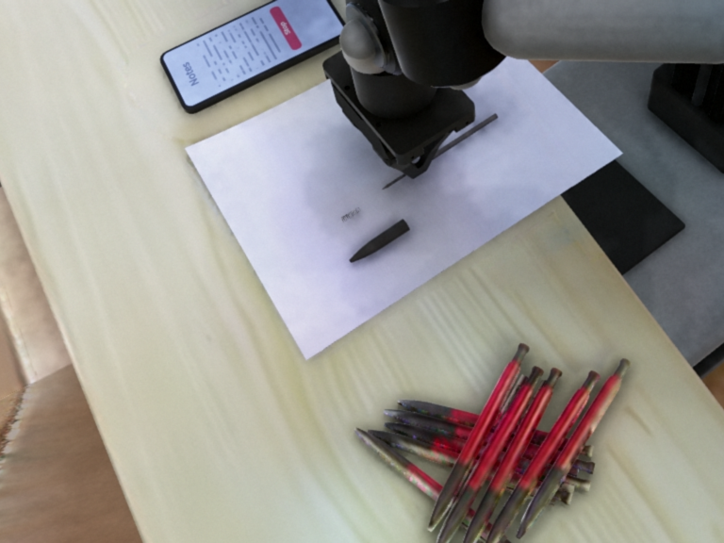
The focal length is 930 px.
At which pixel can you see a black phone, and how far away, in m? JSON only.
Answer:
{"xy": [226, 74], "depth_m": 0.811}

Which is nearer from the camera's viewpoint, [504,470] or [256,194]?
[504,470]

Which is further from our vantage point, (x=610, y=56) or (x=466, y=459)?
(x=466, y=459)

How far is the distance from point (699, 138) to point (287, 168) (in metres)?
0.712

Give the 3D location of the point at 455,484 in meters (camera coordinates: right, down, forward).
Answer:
(0.062, 0.139, 0.611)

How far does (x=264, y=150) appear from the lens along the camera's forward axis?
77.5 centimetres

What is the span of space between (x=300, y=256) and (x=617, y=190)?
0.673 meters

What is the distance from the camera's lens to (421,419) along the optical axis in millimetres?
644

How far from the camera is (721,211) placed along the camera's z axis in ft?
4.040

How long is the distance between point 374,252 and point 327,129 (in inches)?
5.01

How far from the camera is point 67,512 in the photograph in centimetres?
105.1

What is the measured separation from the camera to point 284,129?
2.563 ft

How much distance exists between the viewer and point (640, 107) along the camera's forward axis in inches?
52.07

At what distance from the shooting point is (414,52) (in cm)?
48.1

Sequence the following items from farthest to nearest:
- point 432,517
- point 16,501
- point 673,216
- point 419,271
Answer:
point 673,216, point 16,501, point 419,271, point 432,517

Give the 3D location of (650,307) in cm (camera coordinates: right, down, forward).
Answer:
(37.0, 4.6, 118.8)

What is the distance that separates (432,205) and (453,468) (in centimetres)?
21.4

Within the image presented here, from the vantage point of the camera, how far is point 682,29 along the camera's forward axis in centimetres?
41.8
